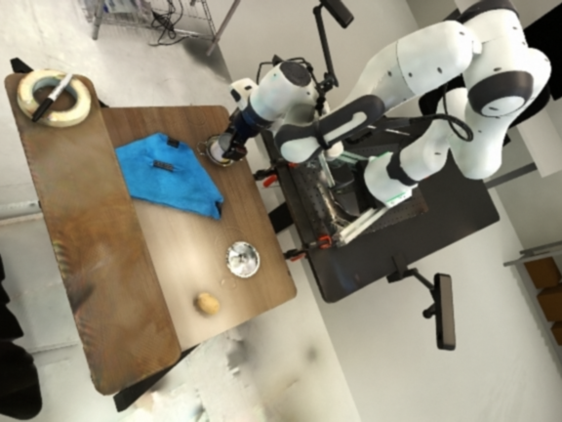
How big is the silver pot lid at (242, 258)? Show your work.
Actual size ≈ 9.6 cm
Edges: (242, 242), (242, 277)
Size in the image = 277 − 242 = 35 px
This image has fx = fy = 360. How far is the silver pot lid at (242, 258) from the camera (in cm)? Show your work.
Distance from the camera = focal length × actual size / size in the image = 360 × 9.6 / 35 = 98.7 cm
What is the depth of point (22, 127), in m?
0.678
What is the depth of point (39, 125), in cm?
69.5
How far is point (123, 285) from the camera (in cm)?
68.6
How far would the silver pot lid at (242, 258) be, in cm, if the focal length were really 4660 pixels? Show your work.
Distance from the camera = focal length × actual size / size in the image = 4660 × 9.6 / 35 = 1278.2 cm
